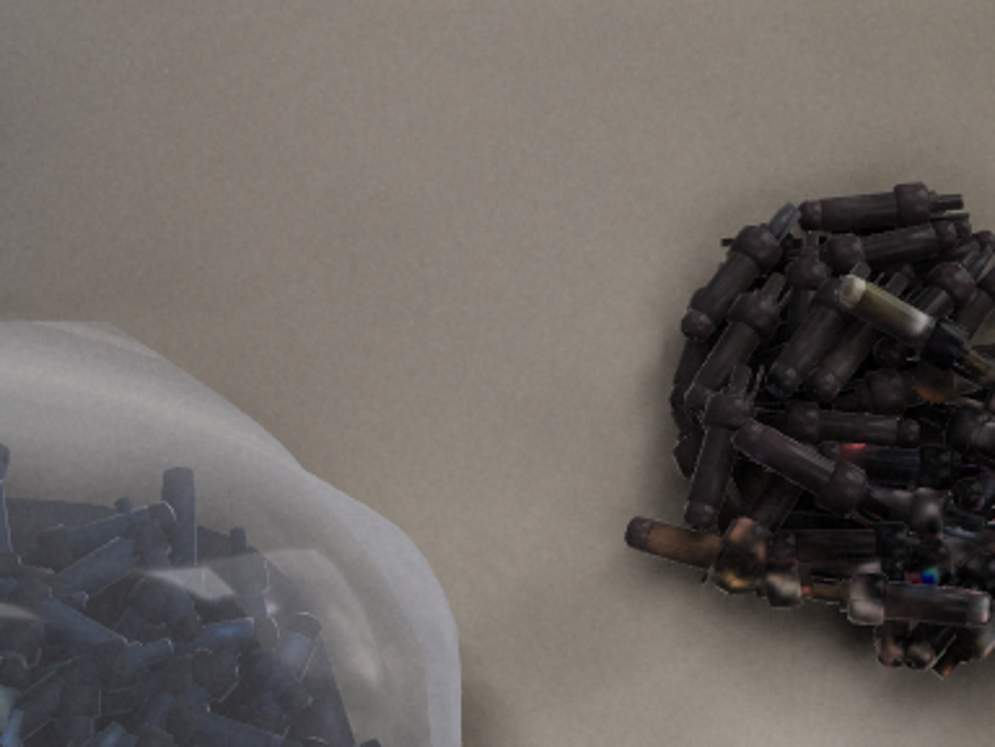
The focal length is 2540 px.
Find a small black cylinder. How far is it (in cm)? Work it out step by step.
Location: (936, 605)
Edge pixels: (813, 595), (992, 603)
Span in pixels = sqrt((992 - 813)^2 + (603 - 595)^2) = 179 px
Actual span: about 1.9 cm
Depth = focal length * actual span / span in pixels = 2540 * 1.9 / 179 = 27.0 cm
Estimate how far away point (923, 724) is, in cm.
27.2
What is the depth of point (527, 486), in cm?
28.4
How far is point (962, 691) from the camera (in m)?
0.274
